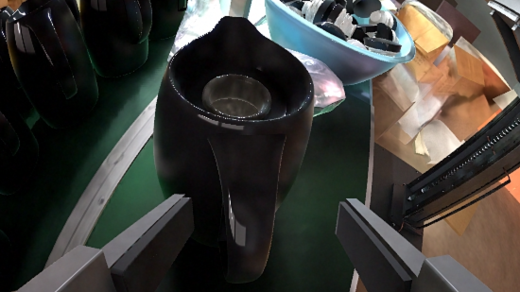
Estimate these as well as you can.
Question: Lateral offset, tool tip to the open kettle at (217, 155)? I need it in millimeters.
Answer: 20 millimetres to the left

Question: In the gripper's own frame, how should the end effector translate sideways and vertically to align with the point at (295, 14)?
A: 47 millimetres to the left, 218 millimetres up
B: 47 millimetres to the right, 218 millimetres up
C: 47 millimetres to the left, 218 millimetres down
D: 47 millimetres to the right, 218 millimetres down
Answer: B: 47 millimetres to the right, 218 millimetres up

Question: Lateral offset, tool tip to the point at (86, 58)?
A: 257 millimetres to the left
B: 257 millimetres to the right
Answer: A: 257 millimetres to the left

